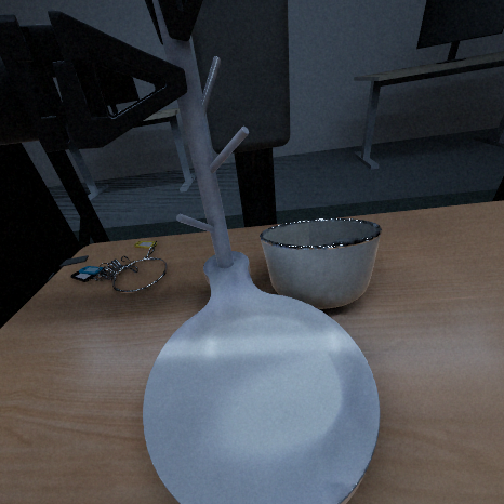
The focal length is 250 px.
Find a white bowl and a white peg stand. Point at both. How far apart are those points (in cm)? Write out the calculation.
White bowl: at (308, 251), depth ≈ 24.0 cm
White peg stand: at (299, 392), depth ≈ 17.6 cm
Offset across the image ≈ 10.4 cm
Depth offset = 24.0 − 17.6 = 6.4 cm
Total distance = √(offset across the image² + depth offset²) = √(10.4² + 6.4²) = 12.2 cm
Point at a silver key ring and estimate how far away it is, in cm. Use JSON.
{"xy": [87, 276], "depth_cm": 42.4}
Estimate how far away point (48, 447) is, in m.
0.217
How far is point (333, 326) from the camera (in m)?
0.215
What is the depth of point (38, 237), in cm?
136.3
